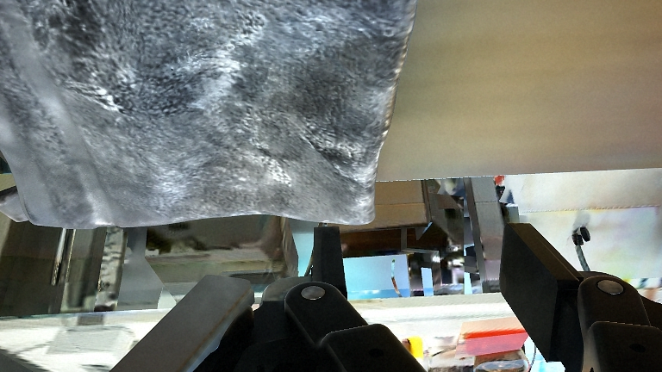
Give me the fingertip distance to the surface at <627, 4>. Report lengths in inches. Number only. 5
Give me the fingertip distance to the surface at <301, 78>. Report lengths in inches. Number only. 3
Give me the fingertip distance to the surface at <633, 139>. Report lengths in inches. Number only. 7
